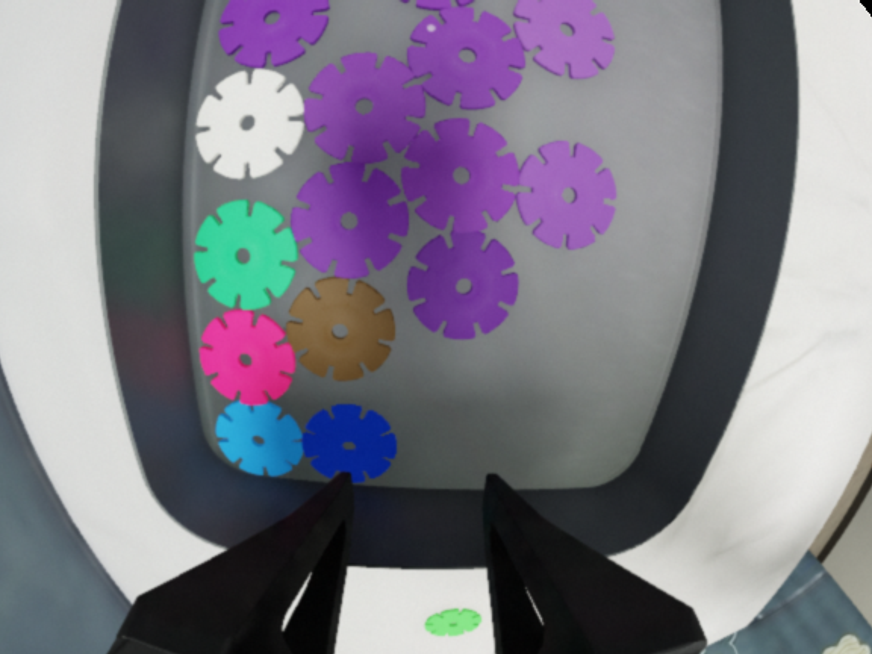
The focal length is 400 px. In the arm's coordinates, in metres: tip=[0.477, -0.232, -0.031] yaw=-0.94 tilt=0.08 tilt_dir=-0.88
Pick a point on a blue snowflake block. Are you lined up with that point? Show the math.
Blue snowflake block: at (376, 424)
Going straight down, the gripper lands at: (414, 446)
Error right in the image ≈ -0.013 m
Error up in the image ≈ 0.012 m
Image right, in the arm's axes = (cos(yaw), sin(yaw)) = (cos(-0.94), sin(-0.94)) = (0.590, -0.808)
Image up, in the arm's axes = (-sin(yaw), cos(yaw)) = (0.808, 0.590)
Move = error right · image right + error up · image up = -0.013 · (0.590, -0.808) + 0.012 · (0.808, 0.590) = (0.002, 0.018) m
Goal = tip + move = (0.477, -0.232) + (0.002, 0.018) = (0.479, -0.214) m
Distance to move = √(0.002² + 0.018²) = 0.018 m
Lined up (within 0.02 m)? 0.018 < 0.02, so yes
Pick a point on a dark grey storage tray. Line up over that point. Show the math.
Dark grey storage tray: at (688, 230)
Going straight down, the gripper lands at: (414, 446)
Error right in the image ≈ 0.094 m
Error up in the image ≈ 0.078 m
Image right, in the arm's axes = (cos(yaw), sin(yaw)) = (cos(-0.94), sin(-0.94)) = (0.590, -0.808)
Image up, in the arm's axes = (-sin(yaw), cos(yaw)) = (0.808, 0.590)
Move = error right · image right + error up · image up = 0.094 · (0.590, -0.808) + 0.078 · (0.808, 0.590) = (0.118, -0.030) m
Goal = tip + move = (0.477, -0.232) + (0.118, -0.030) = (0.595, -0.262) m
Distance to move = √(0.118² + (-0.030)²) = 0.122 m
Lined up to begin with (within 0.02 m)? 0.122 ≥ 0.02, so no
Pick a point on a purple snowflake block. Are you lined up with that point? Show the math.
Purple snowflake block: at (421, 280)
Going straight down, the gripper lands at: (414, 446)
Error right in the image ≈ 0.002 m
Error up in the image ≈ 0.058 m
Image right, in the arm's axes = (cos(yaw), sin(yaw)) = (cos(-0.94), sin(-0.94)) = (0.590, -0.808)
Image up, in the arm's axes = (-sin(yaw), cos(yaw)) = (0.808, 0.590)
Move = error right · image right + error up · image up = 0.002 · (0.590, -0.808) + 0.058 · (0.808, 0.590) = (0.048, 0.033) m
Goal = tip + move = (0.477, -0.232) + (0.048, 0.033) = (0.525, -0.199) m
Distance to move = √(0.048² + 0.033²) = 0.058 m
Lined up (within 0.02 m)? 0.058 ≥ 0.02, so no
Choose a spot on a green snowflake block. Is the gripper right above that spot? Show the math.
Green snowflake block: at (255, 232)
Going straight down, the gripper lands at: (414, 446)
Error right in the image ≈ -0.045 m
Error up in the image ≈ 0.075 m
Image right, in the arm's axes = (cos(yaw), sin(yaw)) = (cos(-0.94), sin(-0.94)) = (0.590, -0.808)
Image up, in the arm's axes = (-sin(yaw), cos(yaw)) = (0.808, 0.590)
Move = error right · image right + error up · image up = -0.045 · (0.590, -0.808) + 0.075 · (0.808, 0.590) = (0.034, 0.081) m
Goal = tip + move = (0.477, -0.232) + (0.034, 0.081) = (0.511, -0.151) m
Distance to move = √(0.034² + 0.081²) = 0.088 m
Lined up (within 0.02 m)? 0.088 ≥ 0.02, so no
